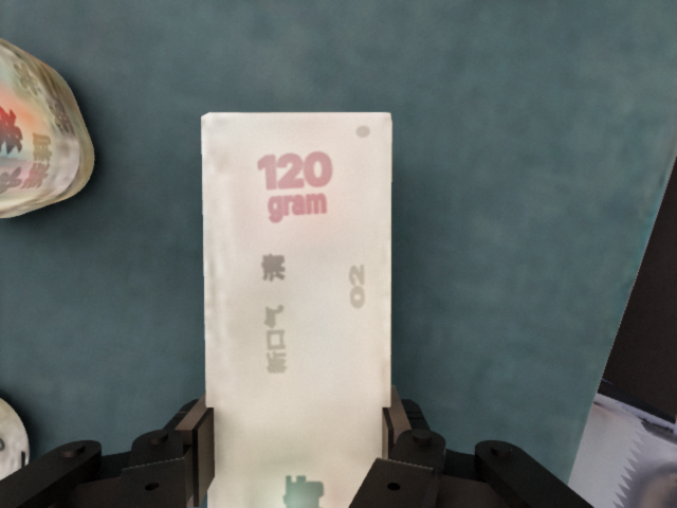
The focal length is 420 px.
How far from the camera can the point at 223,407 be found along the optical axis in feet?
0.430

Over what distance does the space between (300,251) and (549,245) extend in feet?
0.398

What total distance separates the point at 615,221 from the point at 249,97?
17.1cm

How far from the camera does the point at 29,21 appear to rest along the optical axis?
0.184 metres

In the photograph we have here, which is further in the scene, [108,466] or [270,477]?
[270,477]

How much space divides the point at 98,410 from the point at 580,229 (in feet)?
0.762

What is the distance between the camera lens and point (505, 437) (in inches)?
7.59

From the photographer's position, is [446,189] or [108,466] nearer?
[108,466]

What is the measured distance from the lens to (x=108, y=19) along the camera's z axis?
0.604 ft

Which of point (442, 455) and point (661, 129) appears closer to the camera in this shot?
point (442, 455)

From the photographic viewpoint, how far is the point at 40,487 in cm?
8.9

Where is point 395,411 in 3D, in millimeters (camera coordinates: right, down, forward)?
(17, 48, 129)

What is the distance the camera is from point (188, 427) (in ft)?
0.388

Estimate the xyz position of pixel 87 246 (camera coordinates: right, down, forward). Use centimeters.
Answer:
(-11.3, -0.4, 18.9)

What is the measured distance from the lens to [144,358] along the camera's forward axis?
19.2 centimetres

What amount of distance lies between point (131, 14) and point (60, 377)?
0.541 feet

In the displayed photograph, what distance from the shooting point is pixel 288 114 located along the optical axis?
0.127m

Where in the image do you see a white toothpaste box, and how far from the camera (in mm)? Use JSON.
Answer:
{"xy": [262, 272], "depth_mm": 129}
